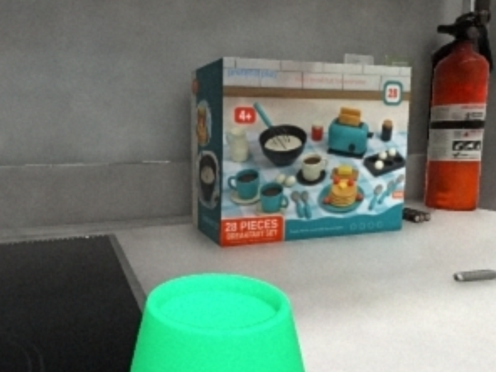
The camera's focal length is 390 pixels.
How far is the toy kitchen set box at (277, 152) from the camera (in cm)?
55.8
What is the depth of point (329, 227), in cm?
54.4
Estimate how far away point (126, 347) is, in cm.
25.6
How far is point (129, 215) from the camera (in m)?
0.62
